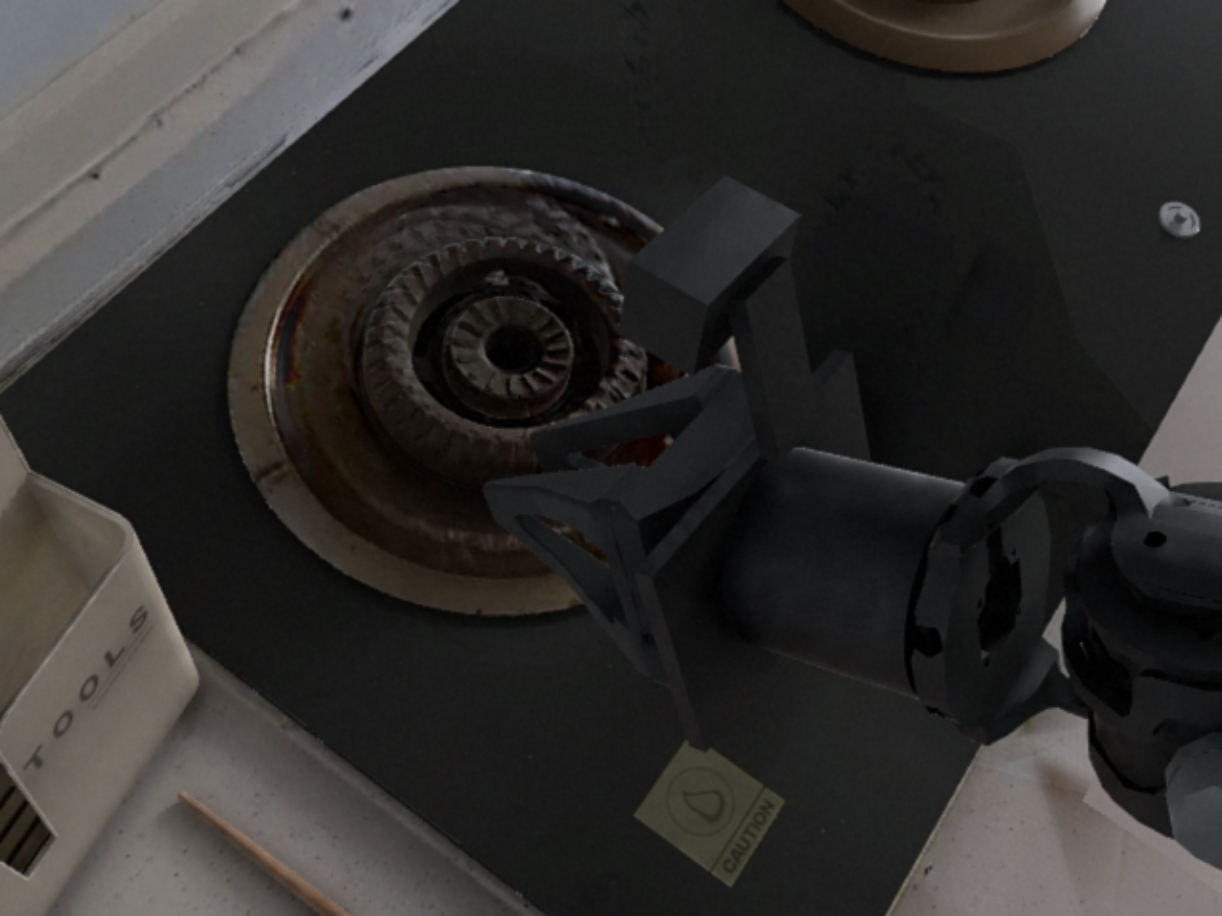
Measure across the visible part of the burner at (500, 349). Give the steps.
True size ≈ 11.6 cm
Endpoints: (395, 439), (596, 270)
Apparent size = sqrt((596 - 395)^2 + (439 - 270)^2) = 263 px
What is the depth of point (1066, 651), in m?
0.314
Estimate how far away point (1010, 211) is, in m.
0.689
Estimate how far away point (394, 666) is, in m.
0.529
